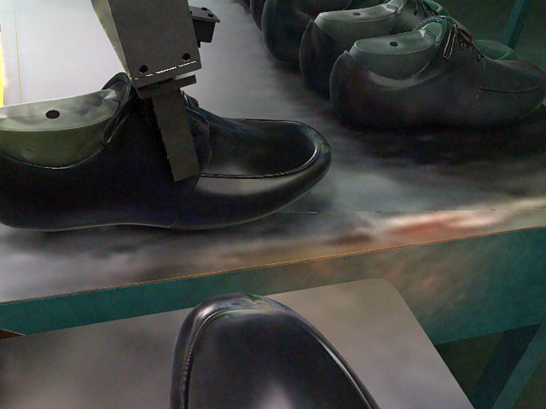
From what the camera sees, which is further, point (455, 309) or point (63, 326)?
point (455, 309)

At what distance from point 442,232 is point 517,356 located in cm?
33.0

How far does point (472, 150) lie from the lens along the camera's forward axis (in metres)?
0.681

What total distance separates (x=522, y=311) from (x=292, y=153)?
333 mm

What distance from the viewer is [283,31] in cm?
72.5

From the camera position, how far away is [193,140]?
0.472 metres

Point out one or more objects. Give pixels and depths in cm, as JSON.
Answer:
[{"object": "black shoe", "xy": [506, 91], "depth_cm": 70.8}]

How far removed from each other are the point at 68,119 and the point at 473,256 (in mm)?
374

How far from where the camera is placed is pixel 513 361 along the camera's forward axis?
80.7cm

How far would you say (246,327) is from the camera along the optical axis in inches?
10.30

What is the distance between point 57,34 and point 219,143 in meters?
0.388

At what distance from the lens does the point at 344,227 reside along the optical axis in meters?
0.549

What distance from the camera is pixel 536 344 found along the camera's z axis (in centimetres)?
78.3

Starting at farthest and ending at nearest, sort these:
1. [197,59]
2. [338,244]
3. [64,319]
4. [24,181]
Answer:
[338,244]
[64,319]
[24,181]
[197,59]

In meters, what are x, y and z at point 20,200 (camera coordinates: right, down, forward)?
(-0.176, -0.003, 0.441)

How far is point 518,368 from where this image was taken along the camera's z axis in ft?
2.654

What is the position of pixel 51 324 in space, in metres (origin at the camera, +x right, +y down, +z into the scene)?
(-0.163, 0.088, 0.465)

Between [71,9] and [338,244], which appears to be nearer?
[338,244]
